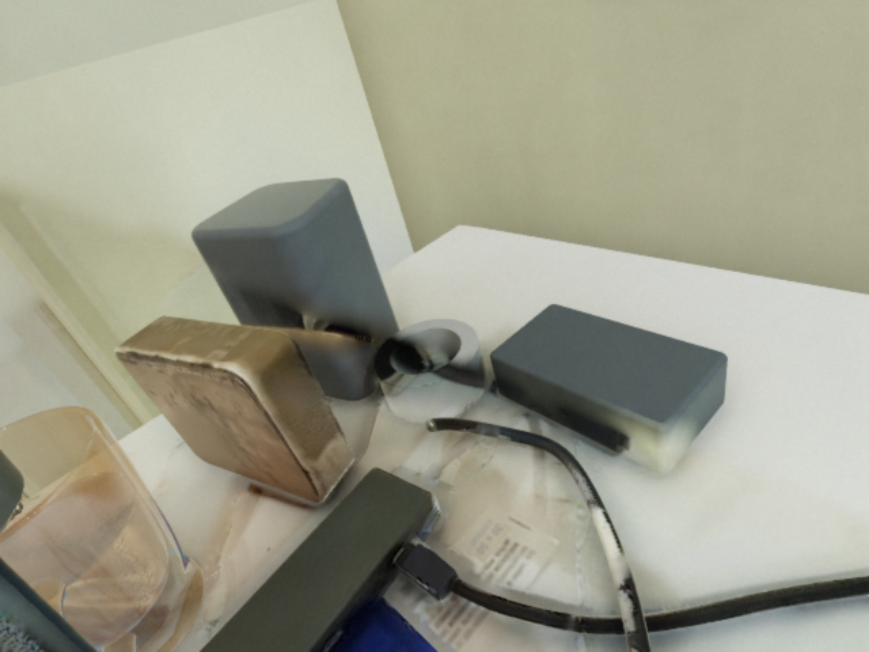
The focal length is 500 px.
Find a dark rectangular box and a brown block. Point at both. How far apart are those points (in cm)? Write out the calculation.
Dark rectangular box: pixel (625, 402), depth ≈ 17.2 cm
Brown block: pixel (273, 389), depth ≈ 16.9 cm
Difference in the image plane ≈ 11.9 cm
Depth difference = 17.2 − 16.9 = 0.3 cm
Total distance = √(difference in the image plane² + depth difference²) = √(11.9² + 0.3²) = 11.9 cm
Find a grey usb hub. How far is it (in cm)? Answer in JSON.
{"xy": [307, 609], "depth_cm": 15.0}
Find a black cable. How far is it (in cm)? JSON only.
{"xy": [629, 609], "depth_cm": 12.0}
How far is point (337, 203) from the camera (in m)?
0.223
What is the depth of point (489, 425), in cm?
19.4
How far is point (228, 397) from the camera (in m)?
0.176
